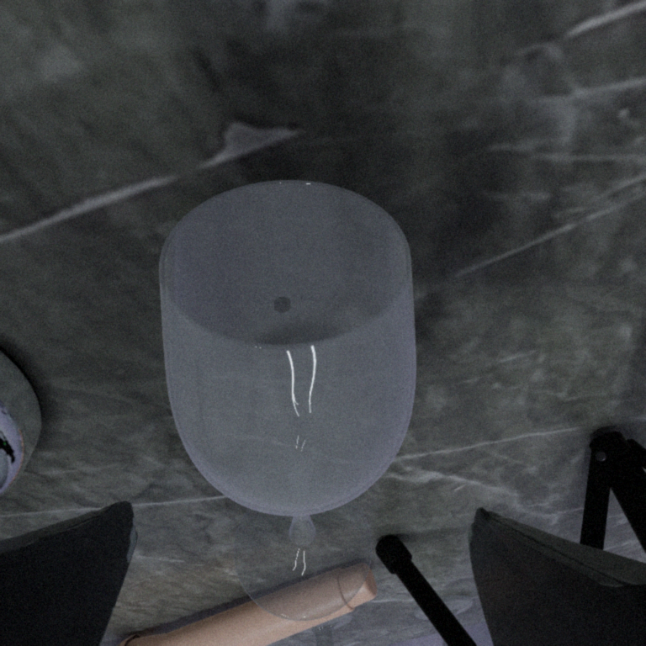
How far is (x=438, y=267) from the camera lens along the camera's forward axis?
205 millimetres

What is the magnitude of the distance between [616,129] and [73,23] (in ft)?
0.507

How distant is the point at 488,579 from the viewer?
0.415ft

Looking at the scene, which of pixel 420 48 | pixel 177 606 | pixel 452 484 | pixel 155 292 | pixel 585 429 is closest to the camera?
pixel 420 48

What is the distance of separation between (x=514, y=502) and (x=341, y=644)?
0.313 m

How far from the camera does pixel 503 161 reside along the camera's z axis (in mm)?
176

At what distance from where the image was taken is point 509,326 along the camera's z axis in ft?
0.776

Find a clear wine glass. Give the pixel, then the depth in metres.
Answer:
[299,410], 0.130 metres

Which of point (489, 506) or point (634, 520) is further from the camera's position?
point (489, 506)

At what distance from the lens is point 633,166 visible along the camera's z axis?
18.4cm

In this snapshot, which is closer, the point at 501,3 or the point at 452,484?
the point at 501,3

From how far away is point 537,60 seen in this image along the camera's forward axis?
153mm

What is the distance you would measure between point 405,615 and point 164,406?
40.5 cm

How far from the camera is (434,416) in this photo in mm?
280

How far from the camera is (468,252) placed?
0.202 metres

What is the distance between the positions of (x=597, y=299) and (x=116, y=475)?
23.5 cm

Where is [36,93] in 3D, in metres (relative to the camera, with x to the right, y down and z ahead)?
(-0.072, -0.057, 0.141)

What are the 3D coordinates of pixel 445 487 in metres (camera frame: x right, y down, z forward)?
(0.074, 0.100, 0.341)
